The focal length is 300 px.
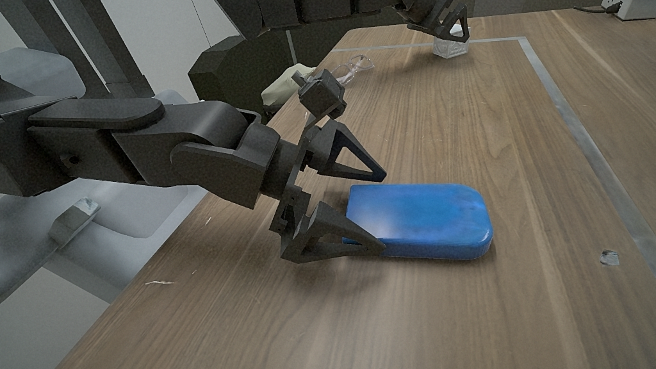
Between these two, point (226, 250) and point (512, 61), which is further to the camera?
point (512, 61)

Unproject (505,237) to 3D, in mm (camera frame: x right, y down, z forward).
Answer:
(169, 51, 283)

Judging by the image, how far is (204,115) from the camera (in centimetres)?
26.1

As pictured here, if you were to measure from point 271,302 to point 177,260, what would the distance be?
0.13 m

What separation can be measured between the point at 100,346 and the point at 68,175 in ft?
0.62

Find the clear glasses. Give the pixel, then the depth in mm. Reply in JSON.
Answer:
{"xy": [360, 61], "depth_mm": 642}

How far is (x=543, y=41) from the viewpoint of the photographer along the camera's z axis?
63.8 centimetres

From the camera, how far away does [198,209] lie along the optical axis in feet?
1.28

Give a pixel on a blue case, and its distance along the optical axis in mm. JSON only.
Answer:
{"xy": [419, 208], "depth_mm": 295}

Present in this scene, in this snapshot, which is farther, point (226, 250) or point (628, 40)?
point (628, 40)

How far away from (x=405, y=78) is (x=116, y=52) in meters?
0.60

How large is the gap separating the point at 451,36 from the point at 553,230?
0.45 meters

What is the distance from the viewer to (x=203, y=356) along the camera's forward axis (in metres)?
0.24

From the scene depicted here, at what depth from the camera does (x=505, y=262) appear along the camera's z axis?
26.4cm

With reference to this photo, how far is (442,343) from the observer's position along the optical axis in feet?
0.73

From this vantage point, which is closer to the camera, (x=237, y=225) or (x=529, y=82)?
(x=237, y=225)

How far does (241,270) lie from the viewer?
303 millimetres

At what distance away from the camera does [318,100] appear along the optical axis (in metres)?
0.22

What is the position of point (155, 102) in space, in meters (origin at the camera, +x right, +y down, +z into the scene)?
(-0.156, -0.074, 0.269)
